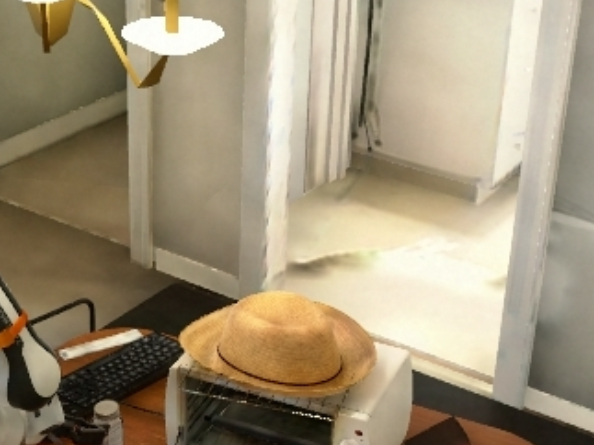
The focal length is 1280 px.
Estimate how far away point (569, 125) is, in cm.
338.6
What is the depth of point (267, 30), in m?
3.81
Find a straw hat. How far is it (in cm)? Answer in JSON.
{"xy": [247, 346], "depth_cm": 205.6}
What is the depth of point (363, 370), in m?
2.12
